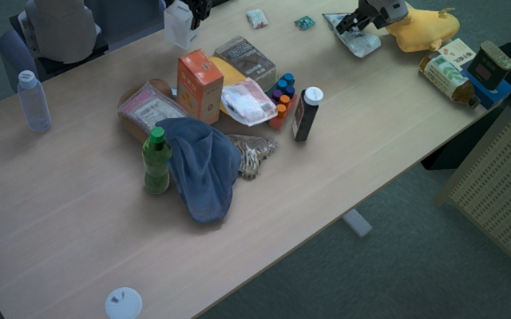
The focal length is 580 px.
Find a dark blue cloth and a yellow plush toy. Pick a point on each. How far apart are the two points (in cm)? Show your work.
Dark blue cloth: at (215, 160), depth ≈ 127.8 cm
Yellow plush toy: at (412, 28), depth ≈ 158.4 cm
Offset across the image ≈ 62.9 cm
Depth offset = 158.4 - 127.8 = 30.6 cm
Straight-line distance = √(offset across the image² + depth offset²) = √(62.9² + 30.6²) = 69.9 cm
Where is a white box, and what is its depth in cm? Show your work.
Pixel: (176, 12)
Opposite edges: (164, 10), (195, 41)
Size in pixels = √((195 - 164)² + (41 - 10)²) = 44 px
Real size ≈ 11.5 cm
Distance from the camera = focal length · real size / size in pixels = 580 · 11.5 / 44 = 151.6 cm
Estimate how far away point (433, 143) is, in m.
1.480
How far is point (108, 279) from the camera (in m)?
1.170
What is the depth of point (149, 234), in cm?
123.6
